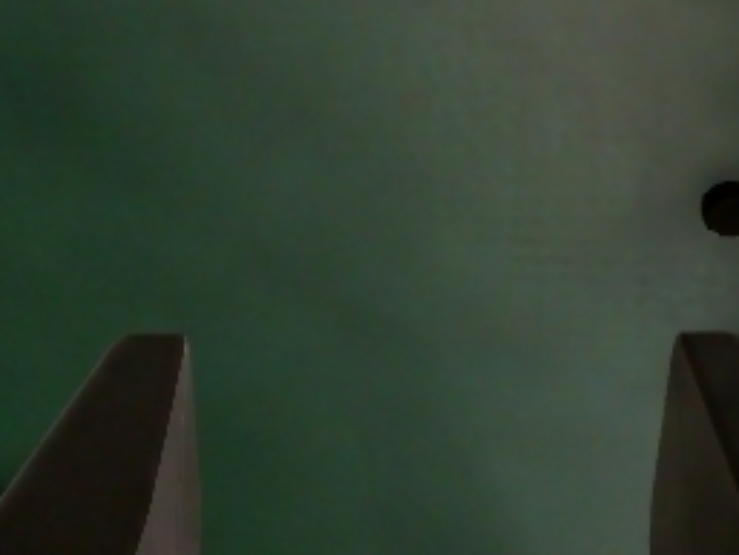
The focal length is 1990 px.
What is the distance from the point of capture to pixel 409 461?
158mm

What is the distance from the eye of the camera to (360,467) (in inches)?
6.26

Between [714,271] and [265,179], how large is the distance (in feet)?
0.109

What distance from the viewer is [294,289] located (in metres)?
0.145

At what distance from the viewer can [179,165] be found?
0.137 m

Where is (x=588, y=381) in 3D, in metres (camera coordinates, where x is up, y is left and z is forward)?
(-0.008, -0.017, 0.152)

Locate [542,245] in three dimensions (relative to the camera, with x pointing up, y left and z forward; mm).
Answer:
(2, -12, 142)

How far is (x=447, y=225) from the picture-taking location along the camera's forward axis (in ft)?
0.462

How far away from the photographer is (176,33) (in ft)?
0.423

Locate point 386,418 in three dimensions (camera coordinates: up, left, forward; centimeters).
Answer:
(-1.1, -0.1, 15.5)

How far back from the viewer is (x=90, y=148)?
0.136 meters

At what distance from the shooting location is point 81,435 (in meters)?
0.078

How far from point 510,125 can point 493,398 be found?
27mm

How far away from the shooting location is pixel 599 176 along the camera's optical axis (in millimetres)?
138
